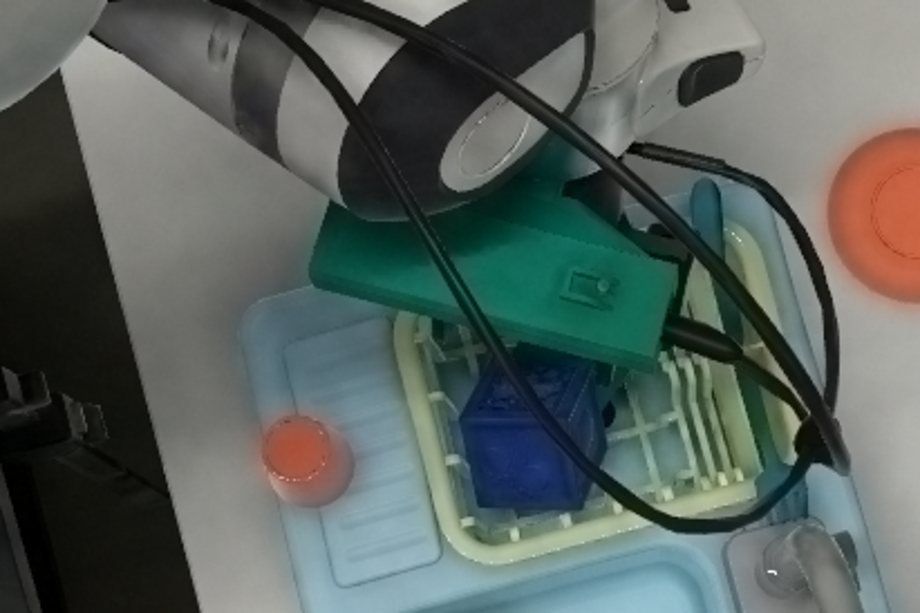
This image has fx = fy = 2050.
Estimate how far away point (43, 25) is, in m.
0.441
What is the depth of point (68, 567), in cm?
170.3
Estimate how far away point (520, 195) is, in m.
0.764
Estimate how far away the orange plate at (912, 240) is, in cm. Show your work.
Actual size ≈ 9.8 cm
Opposite edges: (916, 127), (916, 304)
Apparent size = 304 − 127 = 177 px
Depth = focal length × actual size / apparent size = 2050 × 9.8 / 177 = 113.5 cm
